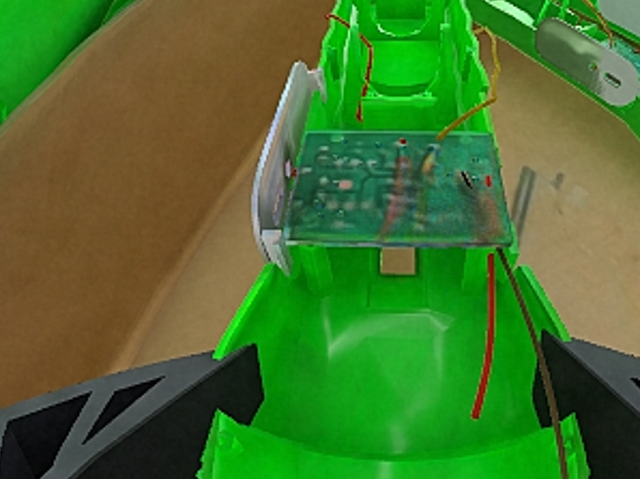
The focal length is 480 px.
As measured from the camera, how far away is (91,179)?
0.369 feet

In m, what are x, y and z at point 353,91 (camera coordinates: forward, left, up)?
(0.112, -0.008, 0.036)

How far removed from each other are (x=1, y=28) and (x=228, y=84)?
7.8 cm

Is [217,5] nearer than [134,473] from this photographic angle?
No

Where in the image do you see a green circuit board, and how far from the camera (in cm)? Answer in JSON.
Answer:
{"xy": [338, 170], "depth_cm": 8.3}

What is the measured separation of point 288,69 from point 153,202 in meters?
0.081

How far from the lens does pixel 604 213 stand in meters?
0.156

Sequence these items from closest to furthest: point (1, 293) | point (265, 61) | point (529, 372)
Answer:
point (529, 372) < point (1, 293) < point (265, 61)

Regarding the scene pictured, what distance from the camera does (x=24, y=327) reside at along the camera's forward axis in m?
0.103

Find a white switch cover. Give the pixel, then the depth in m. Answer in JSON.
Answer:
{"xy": [293, 102], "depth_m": 0.091}

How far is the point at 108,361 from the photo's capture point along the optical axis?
137 mm

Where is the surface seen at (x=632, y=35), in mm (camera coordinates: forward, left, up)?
(165, -135, 88)

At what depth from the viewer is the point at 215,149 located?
159 mm

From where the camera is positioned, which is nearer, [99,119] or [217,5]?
[99,119]

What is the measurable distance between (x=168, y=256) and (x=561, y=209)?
0.455 ft

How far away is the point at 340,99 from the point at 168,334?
9.2cm

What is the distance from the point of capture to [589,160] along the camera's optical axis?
0.170 meters

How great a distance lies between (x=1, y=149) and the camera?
8.5cm

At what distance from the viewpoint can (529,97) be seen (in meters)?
0.192
